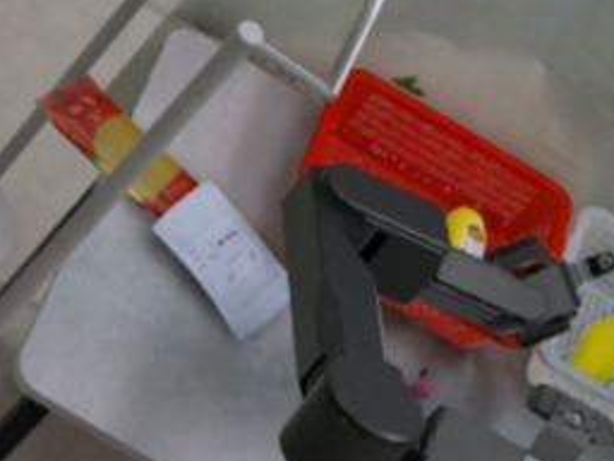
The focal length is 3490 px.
The depth of the white pouch at (x=207, y=219) is 4.27m.
The depth of the spaghetti pack at (x=80, y=116) is 4.25m.
The depth of the spot at pixel (x=473, y=313) is 4.04m.
The depth of the spot at pixel (x=432, y=142) is 4.43m.
